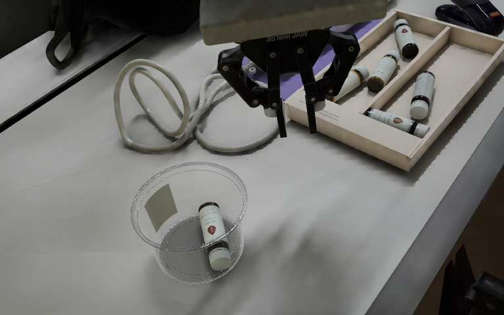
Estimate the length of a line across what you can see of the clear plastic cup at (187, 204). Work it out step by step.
True size ≈ 12.7 cm
Opposite edges: (163, 170), (232, 268)
Apparent size = √((232 - 163)² + (268 - 170)²) = 120 px
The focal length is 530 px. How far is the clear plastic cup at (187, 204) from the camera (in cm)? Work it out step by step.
Depth = focal length · true size / apparent size = 530 · 12.7 / 120 = 56.1 cm
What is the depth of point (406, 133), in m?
0.639
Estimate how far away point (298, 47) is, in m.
0.485
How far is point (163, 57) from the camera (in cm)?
86.5
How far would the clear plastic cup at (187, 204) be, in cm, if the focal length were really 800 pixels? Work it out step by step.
Depth = focal length · true size / apparent size = 800 · 12.7 / 120 = 84.7 cm
